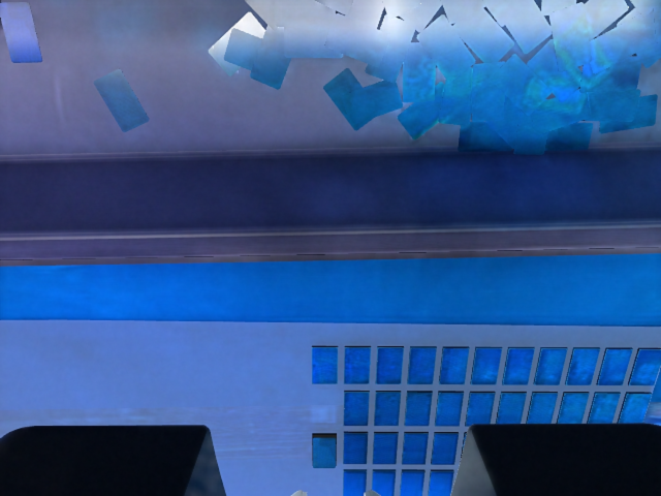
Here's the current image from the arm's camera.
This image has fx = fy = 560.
(1) What's the left-right separation from the fingertips to the small blue rectangle at (x=321, y=445)? Measure in m.
Solution: Left by 0.004 meters
(2) Is pixel (x=465, y=300) on the gripper's line, within 0.05 meters?
(a) No (b) Yes
Solution: (a)
(3) With depth held fixed, what translation aligns the gripper with pixel (x=462, y=132)?
(a) right by 0.031 meters, down by 0.096 meters (b) left by 0.031 meters, down by 0.096 meters (c) right by 0.031 meters, up by 0.096 meters (d) left by 0.031 meters, up by 0.096 meters
Solution: (c)
(4) With 0.059 meters more along my pointing direction, would I still be short of pixel (x=557, y=302)?
(a) No (b) Yes
Solution: (a)
(5) Estimate the vertical offset, in the gripper's own frame, from the end-effector axis to pixel (x=557, y=302).
(a) down by 0.049 meters (b) up by 0.049 meters
Solution: (b)
(6) For pixel (x=557, y=302), what's the left/right correction for the gripper?
(a) right by 0.062 meters (b) left by 0.062 meters
Solution: (a)
(7) How much does the wrist need to advance for the fingertips to be even with the small blue rectangle at (x=321, y=445)? Measure in m.
Solution: 0.021 meters
(8) How far must the jaws travel forward to reach the level of pixel (x=462, y=132)?
(a) 0.028 meters (b) 0.058 meters (c) 0.006 meters (d) 0.014 meters
Solution: (a)
